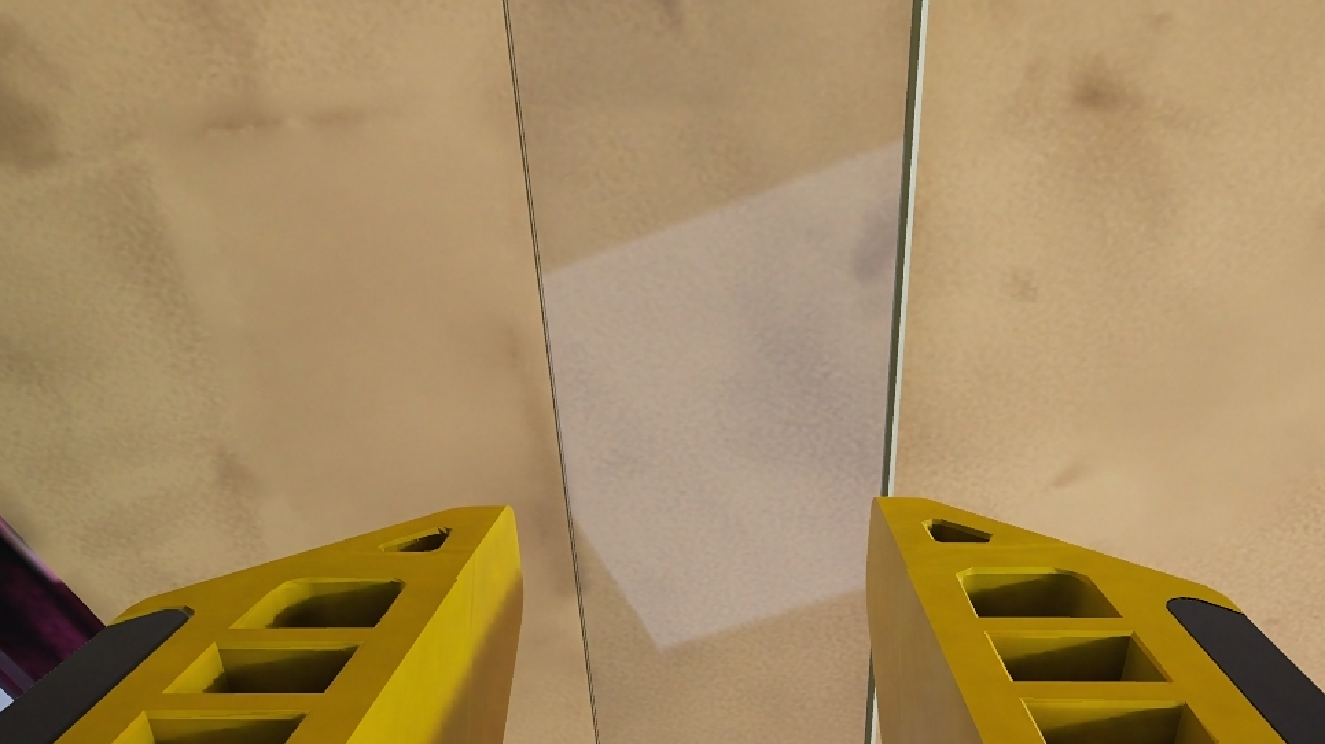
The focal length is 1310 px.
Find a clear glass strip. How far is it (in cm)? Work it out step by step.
Pixel: (788, 225)
Opposite edges: (553, 400), (902, 373)
Size in the image = √((902 − 553)² + (400 − 373)²) = 350 px
Physical size ≈ 5.5 cm
Distance = focal length × physical size ÷ size in the image = 1310 × 5.5 ÷ 350 = 20.6 cm
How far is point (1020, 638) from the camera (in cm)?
10.0
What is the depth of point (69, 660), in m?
0.10
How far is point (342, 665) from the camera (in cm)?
10.0
